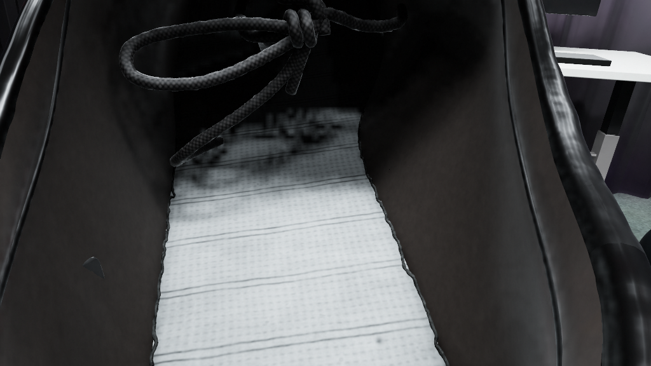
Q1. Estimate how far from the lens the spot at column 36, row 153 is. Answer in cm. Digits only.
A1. 6.2

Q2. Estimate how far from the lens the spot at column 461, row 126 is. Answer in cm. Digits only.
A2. 9.4

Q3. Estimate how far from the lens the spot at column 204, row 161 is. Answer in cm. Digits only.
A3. 13.4

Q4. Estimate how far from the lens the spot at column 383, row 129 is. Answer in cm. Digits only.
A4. 12.5

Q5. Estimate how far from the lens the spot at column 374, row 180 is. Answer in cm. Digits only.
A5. 12.1

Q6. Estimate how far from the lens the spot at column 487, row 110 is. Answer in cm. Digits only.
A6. 8.6

